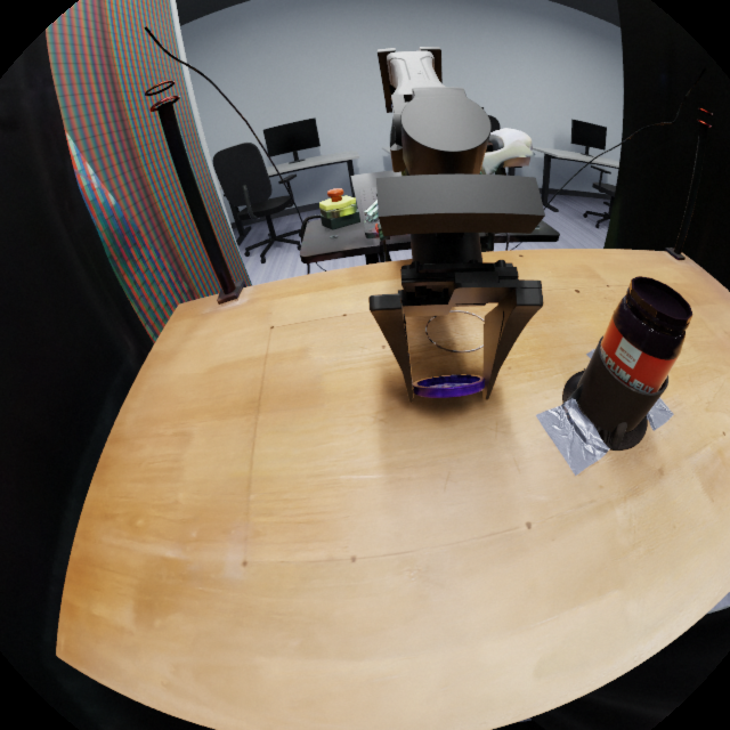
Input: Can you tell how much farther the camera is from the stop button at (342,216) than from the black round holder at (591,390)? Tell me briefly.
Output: Just about 0.469 meters.
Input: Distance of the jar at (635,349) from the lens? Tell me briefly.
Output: 0.180 meters.
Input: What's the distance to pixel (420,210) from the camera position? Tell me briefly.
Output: Pixel (420,210) sits about 0.149 meters away.
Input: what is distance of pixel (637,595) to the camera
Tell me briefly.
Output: Maybe 0.131 meters.
